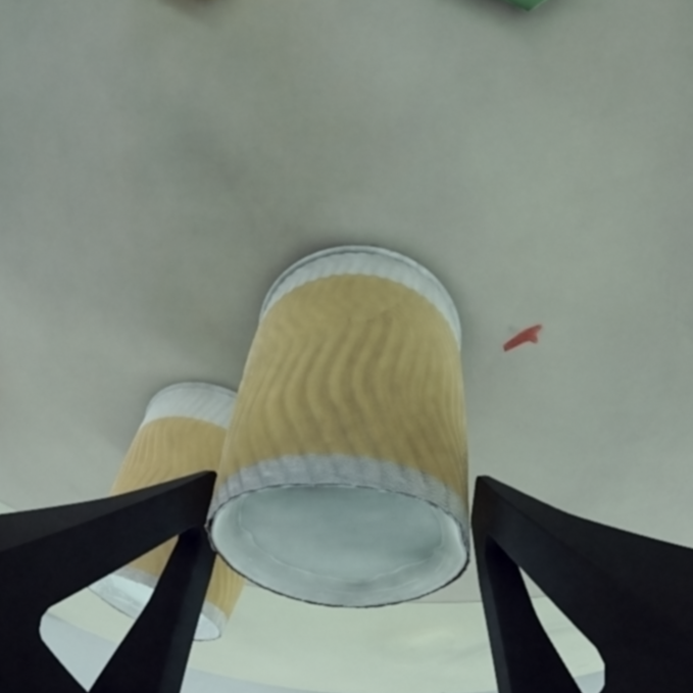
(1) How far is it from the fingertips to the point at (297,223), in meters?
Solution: Around 0.082 meters, I'd say.
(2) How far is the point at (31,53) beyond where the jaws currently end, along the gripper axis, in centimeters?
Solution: Approx. 2.8 centimeters.
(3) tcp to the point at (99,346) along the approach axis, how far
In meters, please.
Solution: That'd be 0.060 meters.
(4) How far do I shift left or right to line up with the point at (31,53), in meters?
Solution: For the point at (31,53): 0.122 meters to the left.
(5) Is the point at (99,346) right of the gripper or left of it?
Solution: Easy: left.
